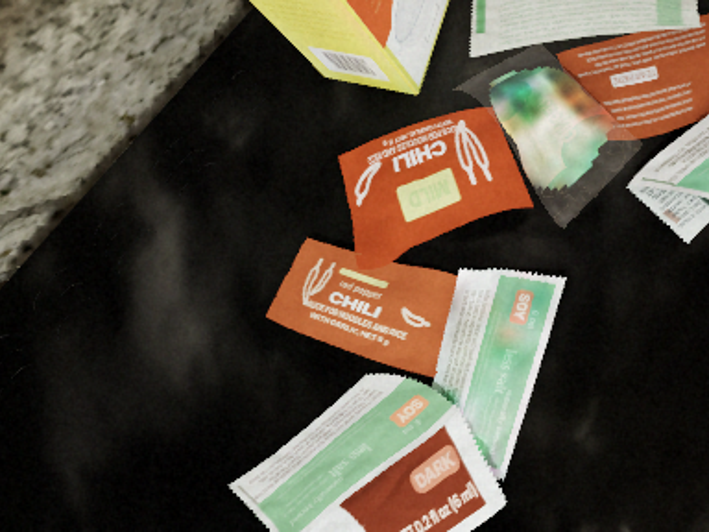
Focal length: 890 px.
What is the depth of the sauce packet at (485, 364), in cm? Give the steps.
True size ≈ 4.1 cm
Edges: (439, 351), (535, 379)
Size in the image = √((535 − 439)² + (379 − 351)²) = 100 px
Distance = focal length × true size ÷ size in the image = 890 × 4.1 ÷ 100 = 36.5 cm
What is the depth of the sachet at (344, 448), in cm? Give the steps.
True size ≈ 8.8 cm
Edges: (258, 518), (425, 384)
Size in the image = √((425 − 258)² + (518 − 384)²) = 214 px
Distance = focal length × true size ÷ size in the image = 890 × 8.8 ÷ 214 = 36.6 cm
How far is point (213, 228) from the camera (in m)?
0.401
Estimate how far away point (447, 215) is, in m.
0.369
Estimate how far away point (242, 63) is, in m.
0.417
